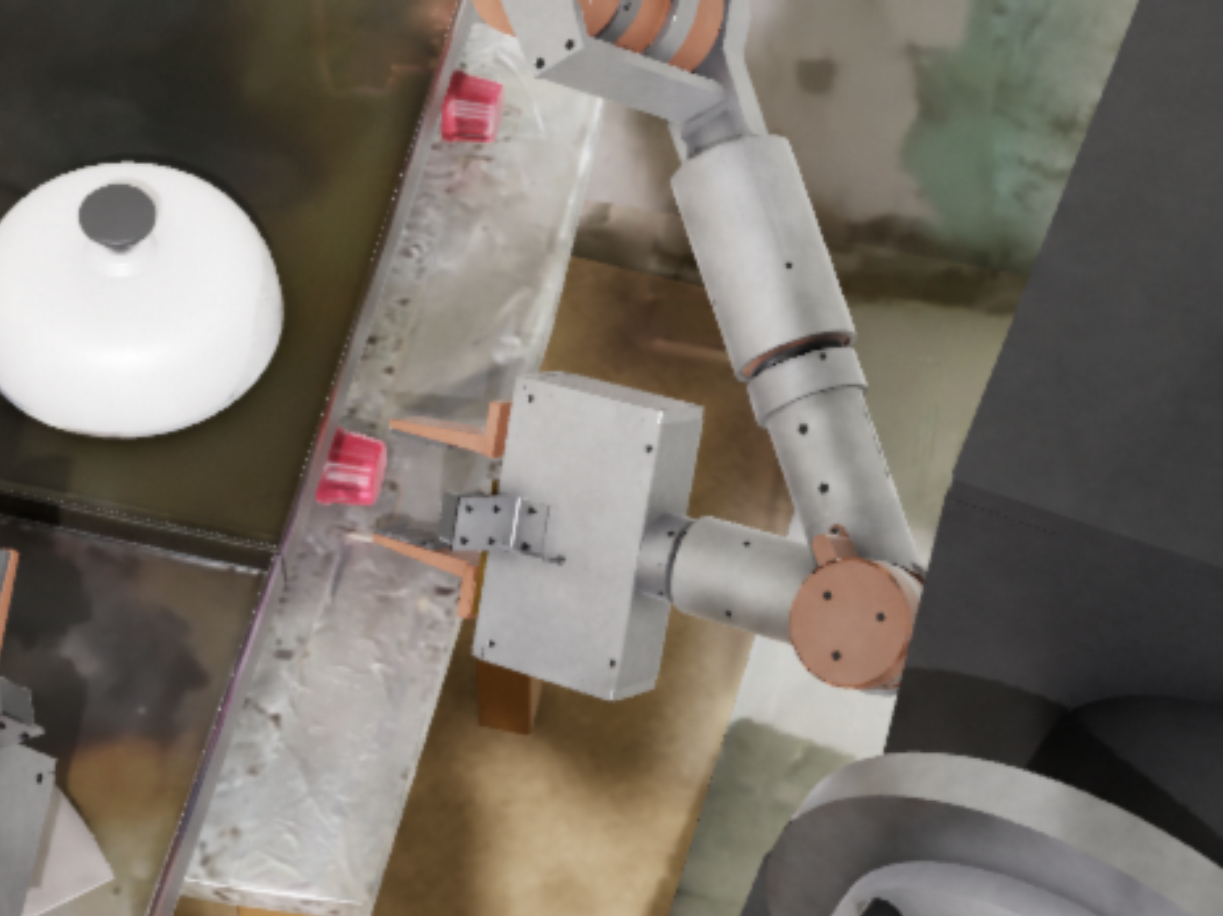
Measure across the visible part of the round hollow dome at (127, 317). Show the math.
True size ≈ 14.8 cm
Opposite edges: (127, 163), (127, 436)
Size in pixels = 436 - 163 = 273 px
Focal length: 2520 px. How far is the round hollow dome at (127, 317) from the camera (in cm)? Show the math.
Depth = focal length × true size / size in pixels = 2520 × 14.8 / 273 = 136.6 cm
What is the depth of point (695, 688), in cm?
212.6
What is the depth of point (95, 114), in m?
1.402
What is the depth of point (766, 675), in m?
2.136
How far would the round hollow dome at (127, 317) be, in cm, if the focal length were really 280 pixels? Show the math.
Depth = focal length × true size / size in pixels = 280 × 14.8 / 273 = 15.2 cm
